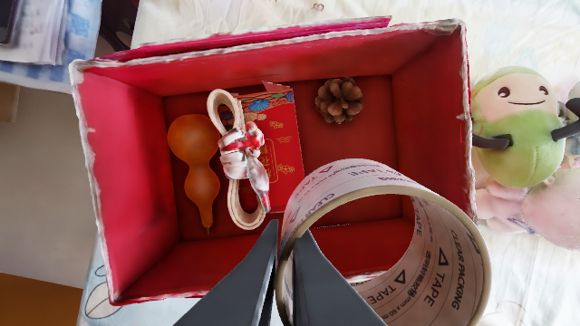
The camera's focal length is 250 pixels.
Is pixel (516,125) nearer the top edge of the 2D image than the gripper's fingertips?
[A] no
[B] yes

[B] yes

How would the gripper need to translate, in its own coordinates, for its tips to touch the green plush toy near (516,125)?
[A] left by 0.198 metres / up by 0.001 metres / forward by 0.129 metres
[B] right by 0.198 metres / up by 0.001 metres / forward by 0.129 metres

[B] right by 0.198 metres / up by 0.001 metres / forward by 0.129 metres

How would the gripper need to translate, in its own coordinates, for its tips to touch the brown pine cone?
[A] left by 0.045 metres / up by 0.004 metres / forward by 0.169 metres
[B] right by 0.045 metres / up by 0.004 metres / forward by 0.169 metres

[B] right by 0.045 metres / up by 0.004 metres / forward by 0.169 metres

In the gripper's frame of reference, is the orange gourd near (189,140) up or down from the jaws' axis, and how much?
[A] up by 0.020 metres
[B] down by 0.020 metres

[B] down by 0.020 metres

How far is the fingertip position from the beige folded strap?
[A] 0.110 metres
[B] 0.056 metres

[A] 0.110 metres

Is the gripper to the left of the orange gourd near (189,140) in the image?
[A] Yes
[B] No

[B] No

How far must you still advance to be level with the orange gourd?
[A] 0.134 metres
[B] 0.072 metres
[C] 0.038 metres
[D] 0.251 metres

[A] 0.134 metres

